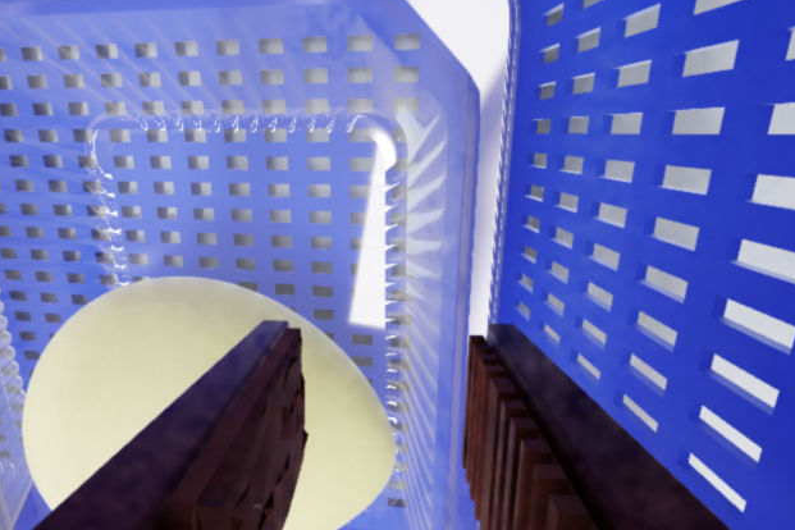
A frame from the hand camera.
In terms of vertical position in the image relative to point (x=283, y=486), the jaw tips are further up.
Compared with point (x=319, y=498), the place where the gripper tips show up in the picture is higher.
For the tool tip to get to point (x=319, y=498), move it 1.4 cm to the left, 3.6 cm down and 2.6 cm forward.
